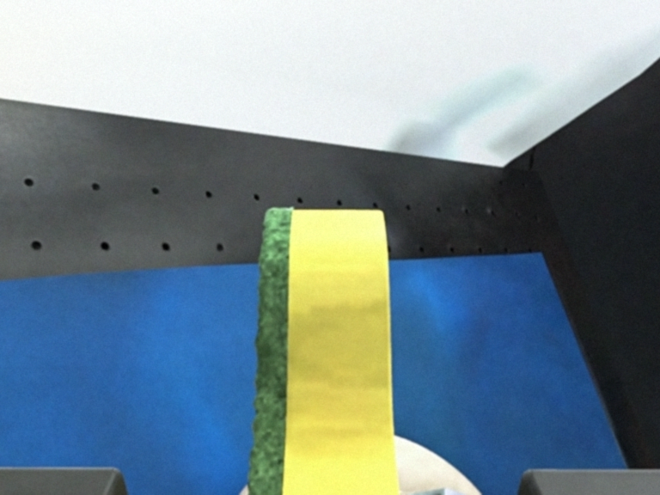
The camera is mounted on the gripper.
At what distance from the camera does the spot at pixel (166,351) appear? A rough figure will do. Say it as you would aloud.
Twenty-nine centimetres.
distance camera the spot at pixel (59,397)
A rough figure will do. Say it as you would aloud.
Twenty-five centimetres.
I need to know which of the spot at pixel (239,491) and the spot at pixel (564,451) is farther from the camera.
The spot at pixel (564,451).
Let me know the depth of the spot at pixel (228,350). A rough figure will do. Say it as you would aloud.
Thirty-one centimetres.
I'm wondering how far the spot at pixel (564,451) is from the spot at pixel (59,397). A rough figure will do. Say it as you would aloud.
Thirty-two centimetres.
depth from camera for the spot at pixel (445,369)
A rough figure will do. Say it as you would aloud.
Thirty-nine centimetres.
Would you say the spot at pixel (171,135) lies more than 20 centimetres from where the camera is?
Yes.
